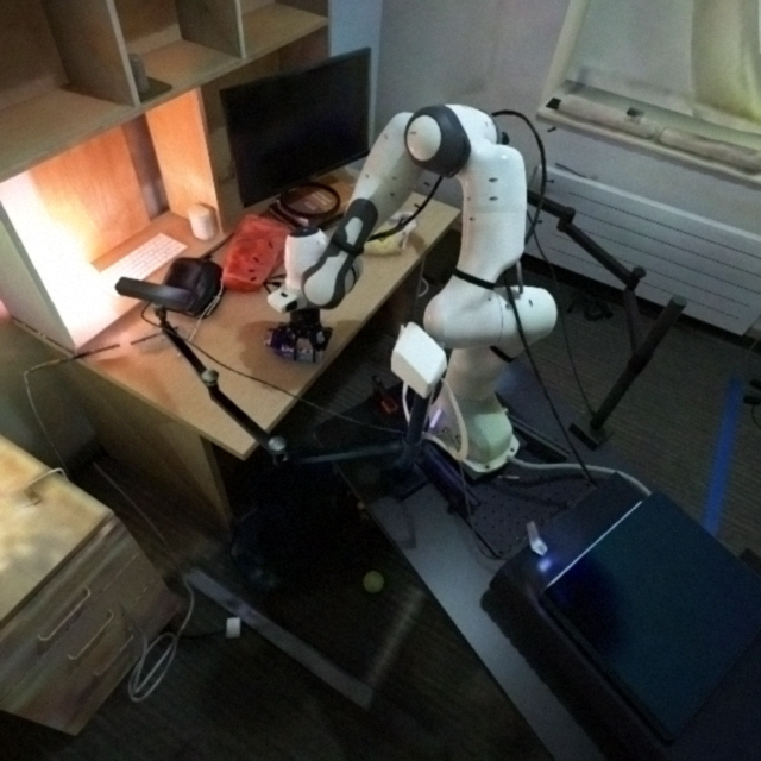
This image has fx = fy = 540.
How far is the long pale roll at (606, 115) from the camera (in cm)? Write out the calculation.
Real size ≈ 43.0 cm
Endpoints: (561, 102), (656, 131)
Apparent size = √((656 - 561)² + (131 - 102)²) = 99 px
Depth = focal length · real size / apparent size = 540 · 43.0 / 99 = 234.5 cm
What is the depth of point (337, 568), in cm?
175.8
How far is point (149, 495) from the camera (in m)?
1.969
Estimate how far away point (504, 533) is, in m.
1.150
